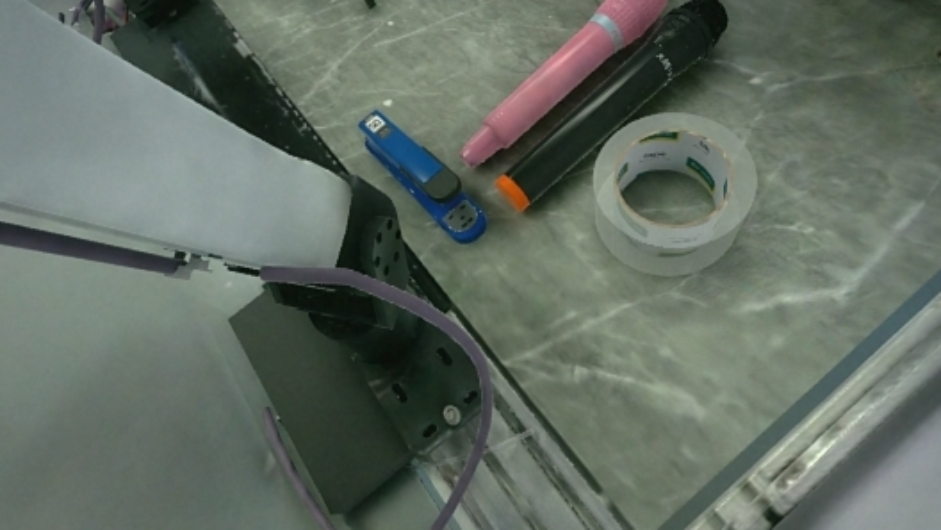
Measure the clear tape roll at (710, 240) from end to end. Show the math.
Physical size ≈ 12.1 cm
Opposite edges: (675, 112), (675, 276)
Size in pixels = 276 − 112 = 164 px
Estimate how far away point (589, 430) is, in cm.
37.5
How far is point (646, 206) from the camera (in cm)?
43.4
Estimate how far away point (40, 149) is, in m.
0.142
